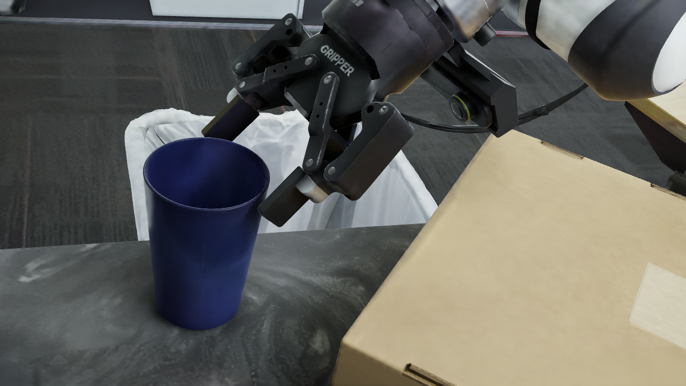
**Question:** How far back from the lens is the dark blue cup located at (x=192, y=267) in cm?
**Answer:** About 49.7 cm.

**Question:** Depth of the spot at pixel (x=424, y=17) from the viewer in cm?
**Answer:** About 46.6 cm.

**Question:** Could you tell me how far apart the spot at pixel (x=451, y=151) and the dark blue cup located at (x=192, y=267) really are in cm?
**Answer:** About 200.6 cm.

**Question:** Depth of the spot at pixel (x=451, y=151) from the viewer in cm?
**Answer:** About 244.5 cm.

**Question:** Find the distance between the spot at pixel (x=424, y=17) and the spot at pixel (x=574, y=353). Answer in cm.
**Answer:** About 22.6 cm.

**Question:** How much distance lies between the spot at pixel (x=337, y=176) and the spot at pixel (x=248, y=126), point to point in cm?
**Answer:** About 63.3 cm.

**Question:** For the spot at pixel (x=248, y=126) and the spot at pixel (x=574, y=353), whose distance to the camera is larger?
**Answer:** The spot at pixel (x=248, y=126).

